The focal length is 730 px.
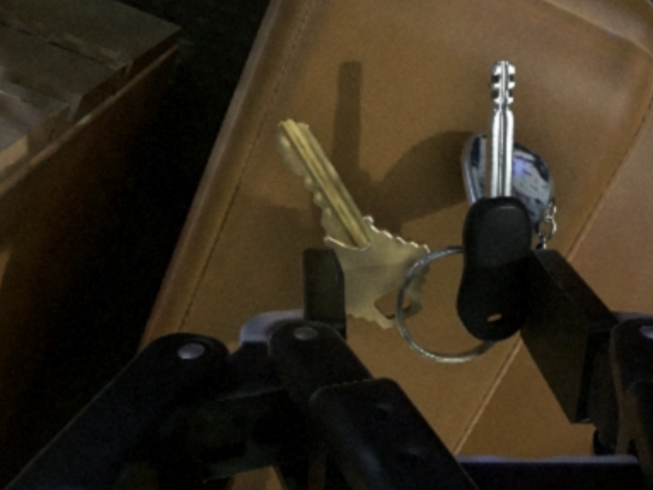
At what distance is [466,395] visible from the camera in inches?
8.98

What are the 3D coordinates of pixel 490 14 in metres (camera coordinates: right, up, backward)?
(0.042, 0.059, -0.187)

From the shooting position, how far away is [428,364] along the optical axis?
0.223m

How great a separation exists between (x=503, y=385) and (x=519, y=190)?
0.347 metres

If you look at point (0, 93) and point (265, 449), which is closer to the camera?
point (265, 449)

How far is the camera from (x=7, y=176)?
1.011ft

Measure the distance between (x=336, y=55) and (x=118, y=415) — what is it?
0.118 meters

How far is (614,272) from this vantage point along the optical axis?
47.5 centimetres

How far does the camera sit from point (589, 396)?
0.136 metres

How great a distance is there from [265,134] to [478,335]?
3.07 inches

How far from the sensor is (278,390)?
0.117 meters

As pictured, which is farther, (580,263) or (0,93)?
(580,263)

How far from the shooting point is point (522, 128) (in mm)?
196

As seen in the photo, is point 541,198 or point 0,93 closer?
point 541,198

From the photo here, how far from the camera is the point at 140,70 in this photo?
58.3 centimetres

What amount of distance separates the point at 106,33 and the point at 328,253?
1.592 ft

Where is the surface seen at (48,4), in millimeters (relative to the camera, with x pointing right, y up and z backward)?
(-229, 198, -588)
